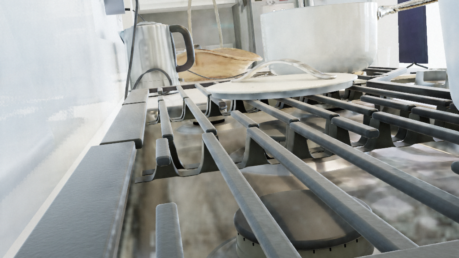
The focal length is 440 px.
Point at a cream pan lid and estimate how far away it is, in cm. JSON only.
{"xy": [300, 88], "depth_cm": 49.6}
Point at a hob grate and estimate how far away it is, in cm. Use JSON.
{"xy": [394, 249], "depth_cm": 13.1}
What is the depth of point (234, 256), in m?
0.258
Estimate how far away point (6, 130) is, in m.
0.292
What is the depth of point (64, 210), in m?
0.191
